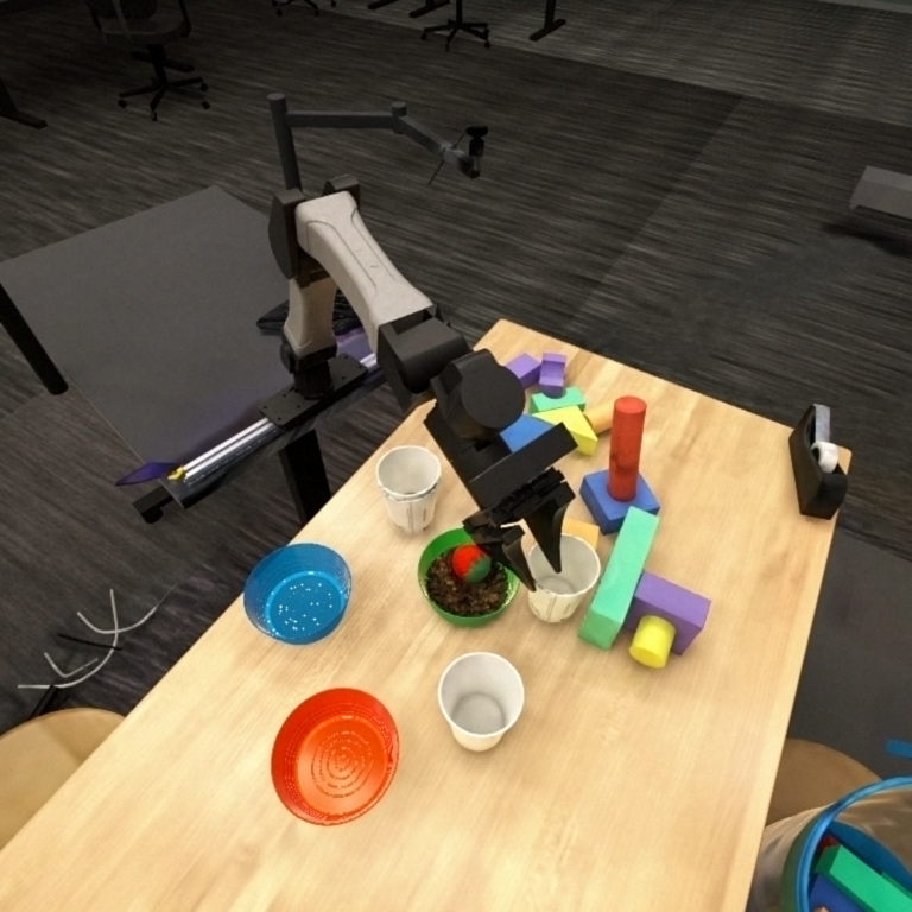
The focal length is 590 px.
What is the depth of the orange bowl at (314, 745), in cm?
55.3
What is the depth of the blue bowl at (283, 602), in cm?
69.9
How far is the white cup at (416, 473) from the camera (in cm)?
71.9
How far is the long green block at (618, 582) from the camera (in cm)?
69.0
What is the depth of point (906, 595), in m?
1.808
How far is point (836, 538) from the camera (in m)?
1.938
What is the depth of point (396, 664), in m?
0.656
